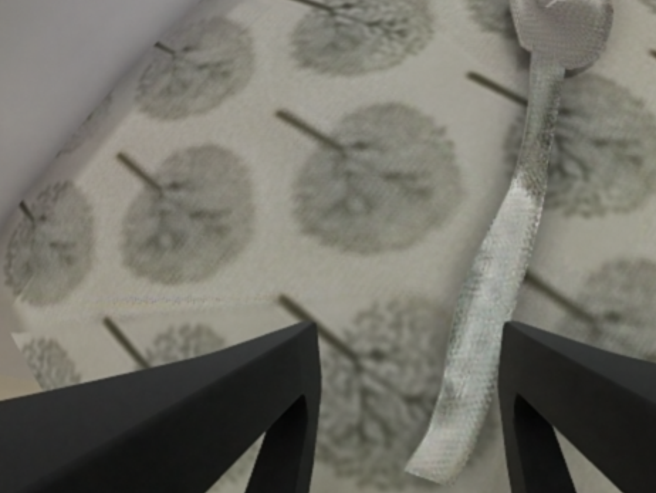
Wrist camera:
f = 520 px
Which is farther from the spot the photo was taken from, the metal spoon at (x=581, y=10) or point (x=9, y=108)?
(A) point (x=9, y=108)
(B) the metal spoon at (x=581, y=10)
=> A
So how far away from us is point (x=581, y=397) in this picture?
(A) 2.3 centimeters
(B) 3.3 centimeters
(C) 6.9 centimeters
(D) 4.8 centimeters
=> D
Where along the depth axis is point (x=43, y=95), counting from the camera?
(A) 18.5 centimeters
(B) 26.1 centimeters
(C) 13.2 centimeters
=> A
Does point (x=190, y=0) appear closer to the camera than point (x=463, y=375) in this picture?
(A) No
(B) Yes
=> A
